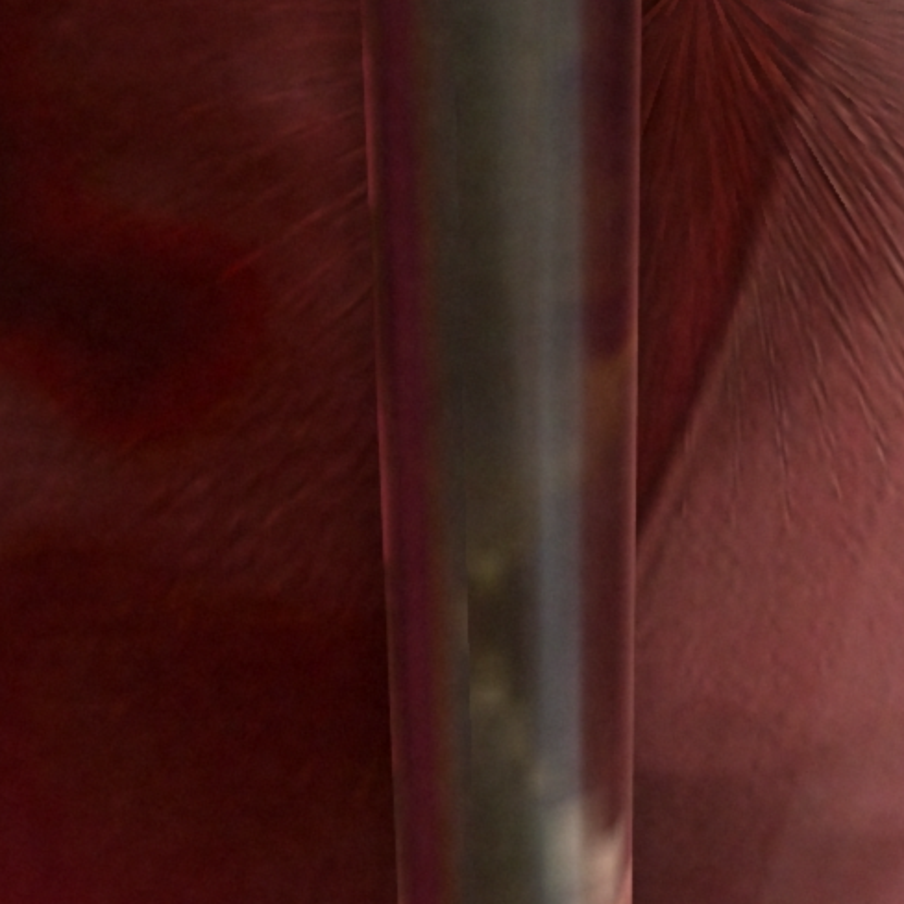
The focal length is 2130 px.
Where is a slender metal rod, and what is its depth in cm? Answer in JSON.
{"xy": [538, 679], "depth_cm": 12.3}
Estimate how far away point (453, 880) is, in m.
0.13
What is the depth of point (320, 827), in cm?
16.8
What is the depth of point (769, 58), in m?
0.14
